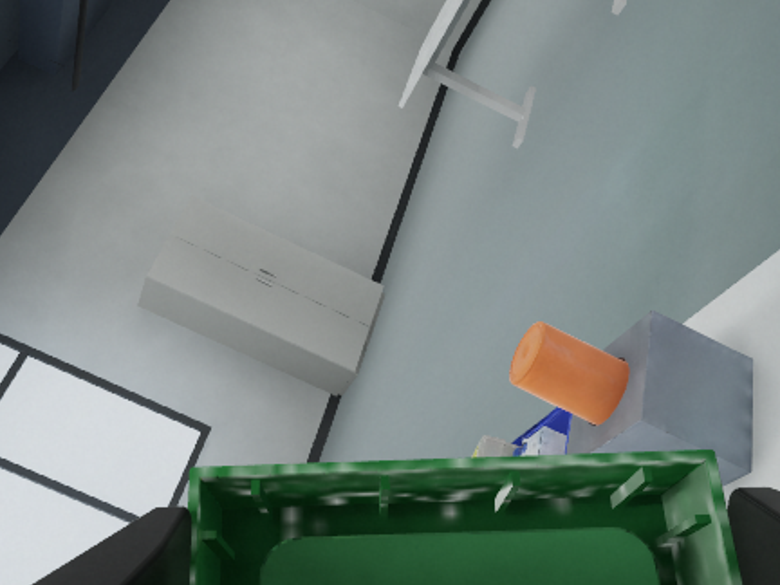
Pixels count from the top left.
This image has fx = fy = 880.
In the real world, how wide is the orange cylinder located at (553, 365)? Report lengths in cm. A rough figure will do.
5 centimetres
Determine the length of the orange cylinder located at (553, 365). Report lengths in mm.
77 millimetres
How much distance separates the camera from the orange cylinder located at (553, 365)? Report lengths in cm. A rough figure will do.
57 centimetres
